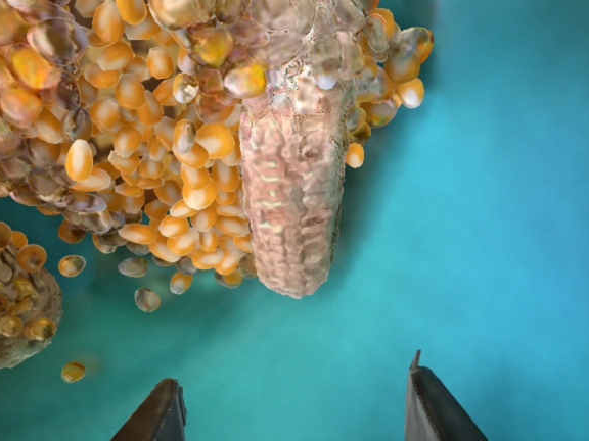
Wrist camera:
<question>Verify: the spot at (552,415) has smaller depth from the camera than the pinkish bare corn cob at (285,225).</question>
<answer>yes</answer>
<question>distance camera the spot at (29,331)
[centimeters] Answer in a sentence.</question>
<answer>The camera is separated from the spot at (29,331) by 14.2 centimeters.</answer>
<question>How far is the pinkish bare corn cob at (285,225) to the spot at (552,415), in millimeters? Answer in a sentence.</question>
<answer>From the pinkish bare corn cob at (285,225) to the spot at (552,415) it is 85 millimeters.</answer>
